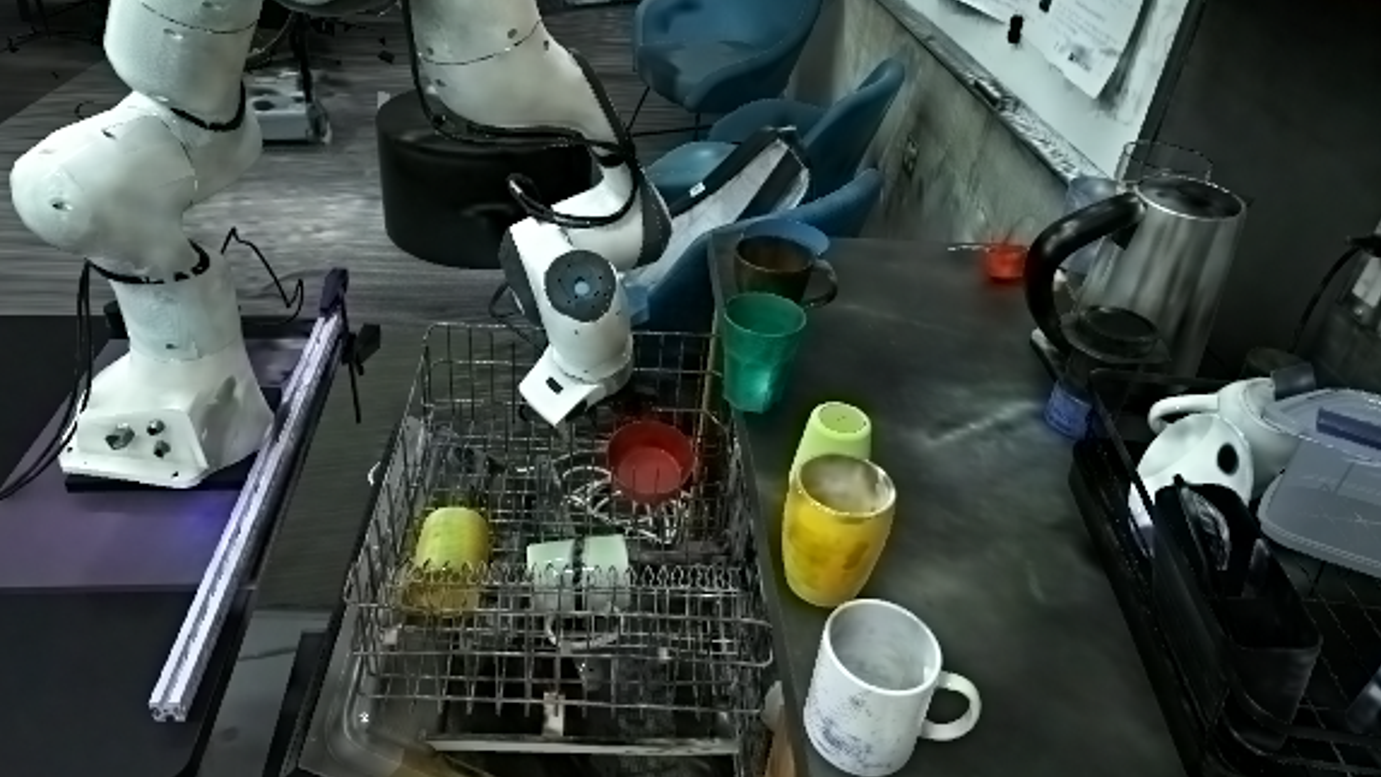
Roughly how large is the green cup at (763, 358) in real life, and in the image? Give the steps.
Real size ≈ 13.1 cm
Edges: (763, 293), (763, 411)
Apparent size = 411 − 293 = 118 px
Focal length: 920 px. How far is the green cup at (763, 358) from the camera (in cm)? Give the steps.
Depth = focal length × real size ÷ apparent size = 920 × 13.1 ÷ 118 = 102.1 cm
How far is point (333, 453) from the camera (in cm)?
221.1
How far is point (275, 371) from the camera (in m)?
1.22
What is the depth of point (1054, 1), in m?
1.88
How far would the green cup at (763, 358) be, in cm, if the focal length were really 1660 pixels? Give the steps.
Depth = focal length × real size ÷ apparent size = 1660 × 13.1 ÷ 118 = 184.3 cm
